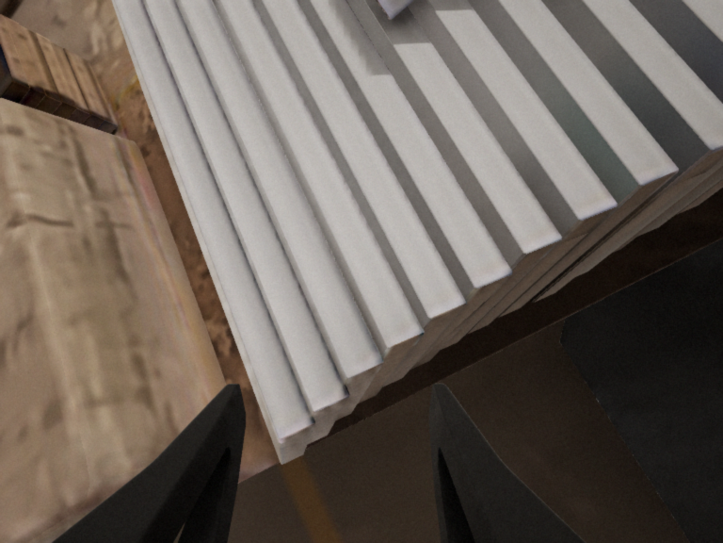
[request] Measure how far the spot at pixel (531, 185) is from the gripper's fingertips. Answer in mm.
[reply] Approx. 87 mm.
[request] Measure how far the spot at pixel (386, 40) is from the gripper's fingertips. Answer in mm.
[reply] Approx. 126 mm.
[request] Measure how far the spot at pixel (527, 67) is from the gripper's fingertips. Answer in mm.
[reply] Approx. 117 mm.
